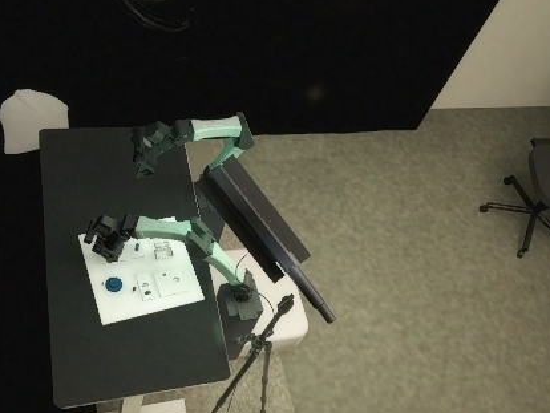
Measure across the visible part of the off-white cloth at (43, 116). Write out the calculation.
True size ≈ 32.7 cm
Edges: (2, 124), (67, 113)
Size in the image = √((67 − 2)² + (124 − 113)²) = 66 px
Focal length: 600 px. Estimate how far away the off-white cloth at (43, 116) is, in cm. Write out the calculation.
Distance = focal length × true size ÷ size in the image = 600 × 32.7 ÷ 66 = 297.3 cm
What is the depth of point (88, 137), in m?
2.586
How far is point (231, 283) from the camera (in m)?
2.207
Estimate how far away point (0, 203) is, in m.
3.135
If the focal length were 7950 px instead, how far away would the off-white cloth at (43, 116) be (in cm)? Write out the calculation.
Distance = focal length × true size ÷ size in the image = 7950 × 32.7 ÷ 66 = 3938.9 cm
